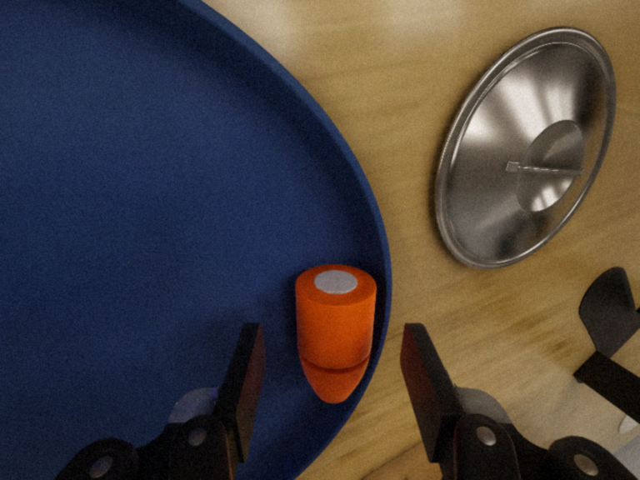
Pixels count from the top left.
the black bookend at (622, 317) distance to camera:
11.1 inches.
the orange carrot at (327, 312) depth:
4.2 inches.
depth of the silver lid at (496, 213):
5.9 inches.
the spot at pixel (137, 327) vs the spot at pixel (252, 25) depth delta:
0.8 inches.
the spot at pixel (372, 173) distance from viewpoint:
5.1 inches.
the spot at pixel (525, 147) vs the spot at pixel (550, 392) closest:
The spot at pixel (525, 147).
